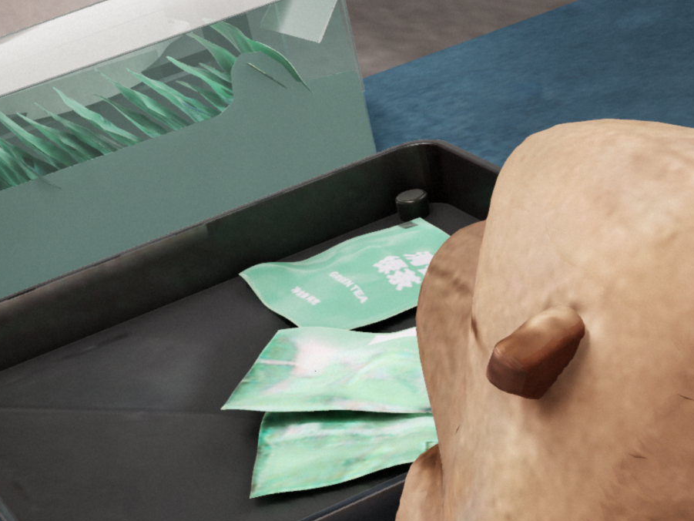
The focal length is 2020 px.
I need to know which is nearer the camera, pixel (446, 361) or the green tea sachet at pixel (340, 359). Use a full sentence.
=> Out of pixel (446, 361) and the green tea sachet at pixel (340, 359), closest to the camera is pixel (446, 361).
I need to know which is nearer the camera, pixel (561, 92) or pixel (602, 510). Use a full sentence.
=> Out of pixel (561, 92) and pixel (602, 510), closest to the camera is pixel (602, 510).
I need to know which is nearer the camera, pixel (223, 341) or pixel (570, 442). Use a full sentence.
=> Out of pixel (223, 341) and pixel (570, 442), closest to the camera is pixel (570, 442).
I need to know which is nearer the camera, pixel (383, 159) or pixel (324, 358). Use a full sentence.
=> Out of pixel (383, 159) and pixel (324, 358), closest to the camera is pixel (324, 358).
